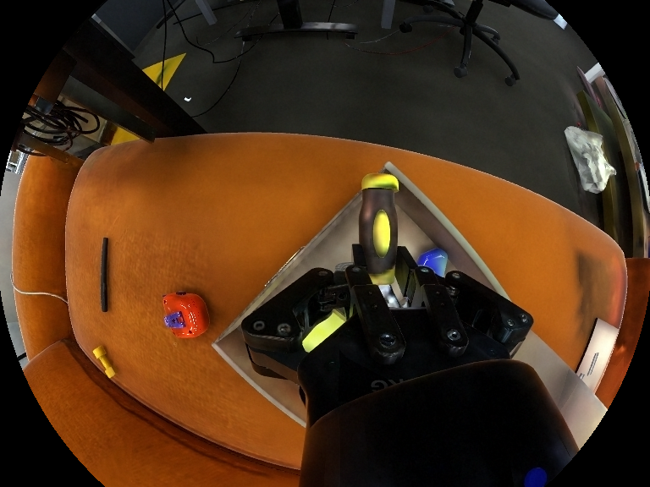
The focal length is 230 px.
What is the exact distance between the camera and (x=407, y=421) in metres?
0.029

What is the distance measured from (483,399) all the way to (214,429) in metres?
0.423

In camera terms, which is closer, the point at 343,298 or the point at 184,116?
the point at 343,298

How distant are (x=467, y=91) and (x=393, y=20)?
577 millimetres

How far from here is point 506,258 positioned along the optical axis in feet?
0.731

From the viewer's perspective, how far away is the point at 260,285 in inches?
9.61

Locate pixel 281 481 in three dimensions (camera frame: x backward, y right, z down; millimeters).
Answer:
(-208, -69, 375)

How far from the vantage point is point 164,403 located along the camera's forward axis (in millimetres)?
265

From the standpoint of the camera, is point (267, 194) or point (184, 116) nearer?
point (267, 194)

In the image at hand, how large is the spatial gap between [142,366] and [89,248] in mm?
255

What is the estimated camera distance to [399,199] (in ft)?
0.704

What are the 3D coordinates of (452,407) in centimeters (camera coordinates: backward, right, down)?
(-2.7, 2.2, 2.8)

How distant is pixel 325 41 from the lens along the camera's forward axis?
743 mm

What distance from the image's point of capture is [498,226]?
23.2 cm

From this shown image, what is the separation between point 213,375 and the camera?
24.8 centimetres

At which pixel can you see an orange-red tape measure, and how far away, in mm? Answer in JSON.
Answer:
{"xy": [185, 313], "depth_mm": 215}

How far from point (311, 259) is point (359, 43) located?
1.058m

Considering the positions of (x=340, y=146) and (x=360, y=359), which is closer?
(x=360, y=359)
